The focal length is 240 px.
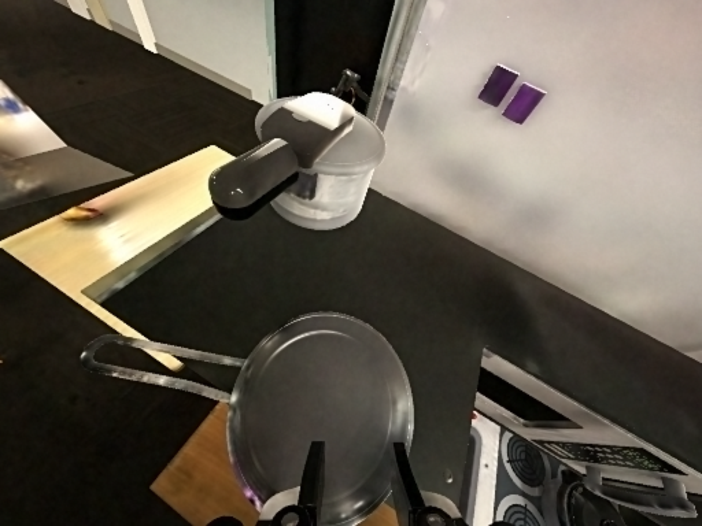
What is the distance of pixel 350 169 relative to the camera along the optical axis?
0.200 metres

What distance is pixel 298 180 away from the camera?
202mm

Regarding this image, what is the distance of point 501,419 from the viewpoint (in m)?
0.343

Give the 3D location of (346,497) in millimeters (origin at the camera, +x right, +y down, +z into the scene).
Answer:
(-3, 146, 147)

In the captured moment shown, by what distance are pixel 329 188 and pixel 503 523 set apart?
217 mm

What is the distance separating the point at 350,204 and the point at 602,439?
374 mm

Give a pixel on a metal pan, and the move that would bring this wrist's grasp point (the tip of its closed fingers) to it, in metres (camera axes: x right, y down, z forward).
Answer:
[291,392], offset (-0.048, -0.003, 0.057)

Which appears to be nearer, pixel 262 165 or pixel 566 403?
pixel 262 165

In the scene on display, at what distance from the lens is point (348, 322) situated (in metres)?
0.193

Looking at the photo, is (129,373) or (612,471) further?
(612,471)

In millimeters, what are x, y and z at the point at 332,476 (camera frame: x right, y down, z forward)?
(-12, 139, 154)

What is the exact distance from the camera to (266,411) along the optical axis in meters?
0.165

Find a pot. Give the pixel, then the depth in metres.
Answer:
[322,196], 0.223 metres

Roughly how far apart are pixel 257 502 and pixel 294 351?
8.6 cm

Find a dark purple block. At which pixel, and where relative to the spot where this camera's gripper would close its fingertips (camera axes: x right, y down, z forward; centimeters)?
[497,91], offset (24.1, -38.7, 27.7)

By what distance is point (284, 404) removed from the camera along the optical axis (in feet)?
0.555

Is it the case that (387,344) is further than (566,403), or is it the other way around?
(566,403)

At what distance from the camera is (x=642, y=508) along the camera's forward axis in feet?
0.848

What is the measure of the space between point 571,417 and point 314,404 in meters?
0.286

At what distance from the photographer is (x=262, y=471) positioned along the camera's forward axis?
146mm
